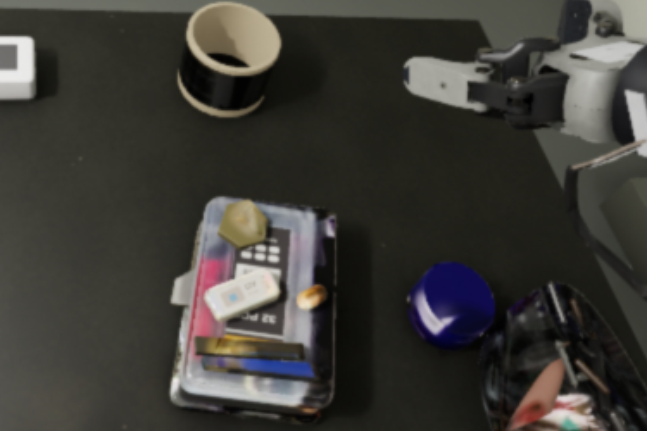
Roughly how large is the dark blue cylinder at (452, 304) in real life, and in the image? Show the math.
Physical size: about 7.5 cm
Edges: (420, 336), (481, 276)
Size in pixels = sqrt((481 - 420)^2 + (336 - 276)^2) = 86 px
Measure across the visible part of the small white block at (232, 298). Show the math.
Physical size: about 5.5 cm
Edges: (208, 308), (275, 281)
Size in pixels = sqrt((275 - 208)^2 + (308 - 281)^2) = 72 px
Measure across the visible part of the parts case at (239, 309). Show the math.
Physical size: about 11.6 cm
Edges: (184, 308), (334, 311)
Size in pixels = sqrt((334 - 184)^2 + (311 - 308)^2) = 150 px
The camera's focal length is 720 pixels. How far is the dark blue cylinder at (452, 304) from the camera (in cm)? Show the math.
Depth = focal length * physical size / size in pixels = 720 * 7.5 / 86 = 62.8 cm
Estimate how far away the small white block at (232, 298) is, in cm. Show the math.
Depth = focal length * physical size / size in pixels = 720 * 5.5 / 72 = 55.0 cm
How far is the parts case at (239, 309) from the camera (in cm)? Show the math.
Depth = focal length * physical size / size in pixels = 720 * 11.6 / 150 = 55.7 cm
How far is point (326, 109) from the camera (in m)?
0.760
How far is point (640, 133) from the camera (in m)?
0.325
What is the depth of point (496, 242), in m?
0.712
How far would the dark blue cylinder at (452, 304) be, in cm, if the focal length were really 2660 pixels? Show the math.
Depth = focal length * physical size / size in pixels = 2660 * 7.5 / 86 = 232.0 cm
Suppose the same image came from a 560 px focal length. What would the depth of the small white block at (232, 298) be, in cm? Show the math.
Depth = focal length * physical size / size in pixels = 560 * 5.5 / 72 = 42.8 cm
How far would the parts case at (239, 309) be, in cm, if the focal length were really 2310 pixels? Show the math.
Depth = focal length * physical size / size in pixels = 2310 * 11.6 / 150 = 178.6 cm
